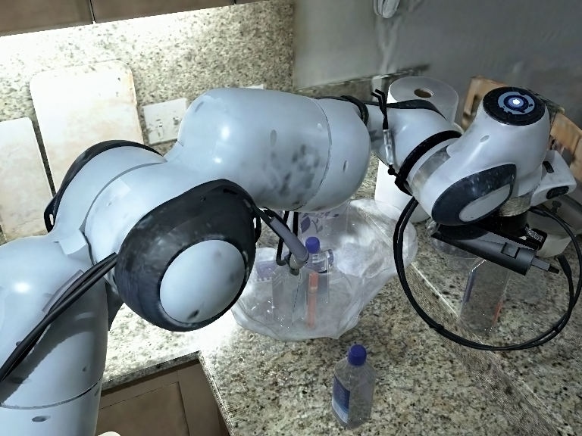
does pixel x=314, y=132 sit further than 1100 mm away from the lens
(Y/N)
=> N
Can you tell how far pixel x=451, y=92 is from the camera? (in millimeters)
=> The z-distance from the camera to pixel x=451, y=92 is 1208 mm.
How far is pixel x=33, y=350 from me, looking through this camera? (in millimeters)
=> From the lens, pixel x=33, y=350 is about 409 mm away.
